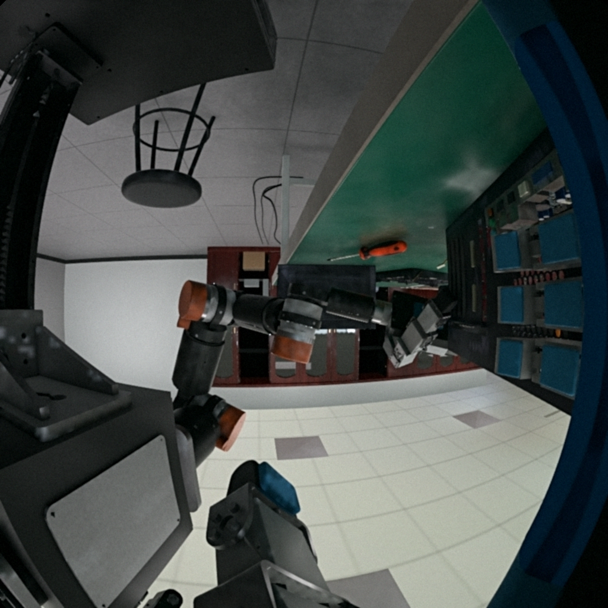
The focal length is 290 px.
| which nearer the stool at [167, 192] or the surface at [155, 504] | The surface at [155, 504]. |
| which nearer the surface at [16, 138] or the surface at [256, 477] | The surface at [256, 477]. |
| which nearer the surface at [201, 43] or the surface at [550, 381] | The surface at [550, 381]. |
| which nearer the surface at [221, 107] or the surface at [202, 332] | The surface at [202, 332]. |
